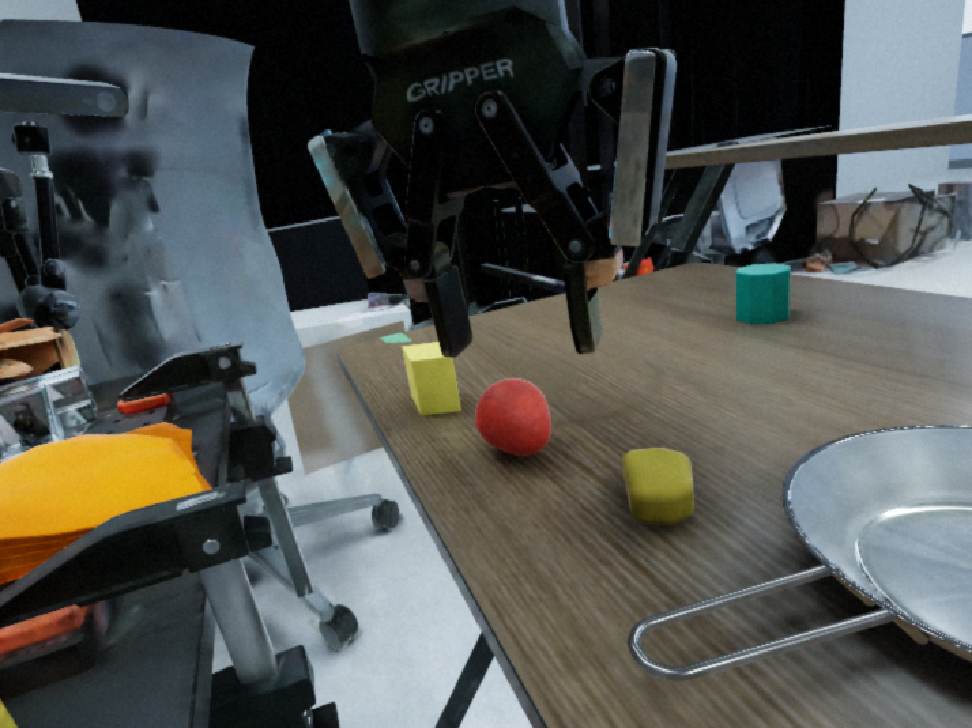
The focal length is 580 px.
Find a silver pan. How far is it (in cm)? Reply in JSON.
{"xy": [915, 515], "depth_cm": 22.3}
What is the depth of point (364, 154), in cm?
23.5
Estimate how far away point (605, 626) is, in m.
0.199
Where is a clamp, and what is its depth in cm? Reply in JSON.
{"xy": [56, 592], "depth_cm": 21.7}
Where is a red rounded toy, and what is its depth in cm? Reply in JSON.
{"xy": [520, 406], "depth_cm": 30.2}
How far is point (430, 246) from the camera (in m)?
0.239
